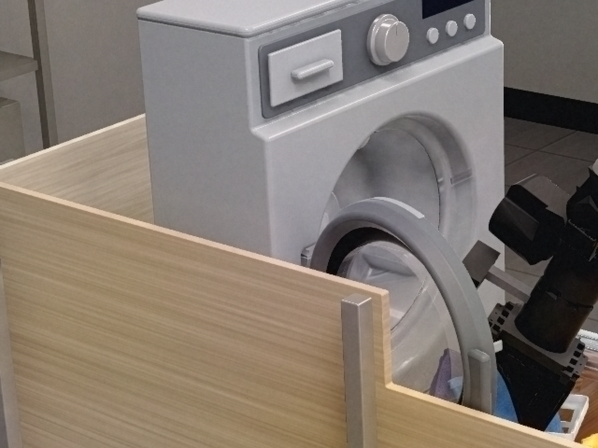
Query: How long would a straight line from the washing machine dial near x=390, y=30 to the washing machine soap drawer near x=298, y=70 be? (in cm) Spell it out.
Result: twelve centimetres
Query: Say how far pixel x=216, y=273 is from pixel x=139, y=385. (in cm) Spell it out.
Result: nineteen centimetres
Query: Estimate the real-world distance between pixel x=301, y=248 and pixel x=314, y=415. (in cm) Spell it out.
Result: sixteen centimetres
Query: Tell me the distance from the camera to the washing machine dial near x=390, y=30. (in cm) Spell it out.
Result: one hundred sixty-eight centimetres
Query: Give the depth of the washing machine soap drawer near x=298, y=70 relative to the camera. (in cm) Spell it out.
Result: one hundred sixty centimetres
